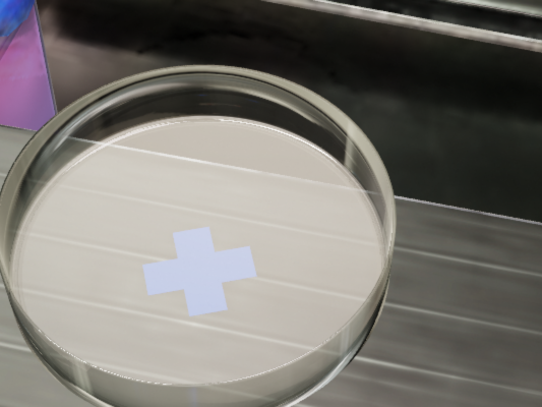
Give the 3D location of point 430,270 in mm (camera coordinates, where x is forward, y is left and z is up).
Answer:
(324, -37, -16)

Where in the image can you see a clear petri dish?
[186, 250]

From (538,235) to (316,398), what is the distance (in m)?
0.069

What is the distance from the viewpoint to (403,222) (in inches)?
13.10

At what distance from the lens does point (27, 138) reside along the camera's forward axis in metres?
0.350

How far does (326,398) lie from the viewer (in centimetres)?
30.4

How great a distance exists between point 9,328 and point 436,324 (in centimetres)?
9.7

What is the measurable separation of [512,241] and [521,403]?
44 millimetres

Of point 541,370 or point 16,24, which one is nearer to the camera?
point 541,370

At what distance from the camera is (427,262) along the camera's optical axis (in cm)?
32.6

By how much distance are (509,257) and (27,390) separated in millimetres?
115

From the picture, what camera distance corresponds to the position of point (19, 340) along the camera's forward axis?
12.35 inches

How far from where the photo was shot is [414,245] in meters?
0.329

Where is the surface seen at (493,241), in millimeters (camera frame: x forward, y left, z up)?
(329, -53, -9)

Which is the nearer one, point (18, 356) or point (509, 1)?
point (18, 356)

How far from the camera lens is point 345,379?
1.006ft

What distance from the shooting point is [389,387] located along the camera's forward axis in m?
0.305
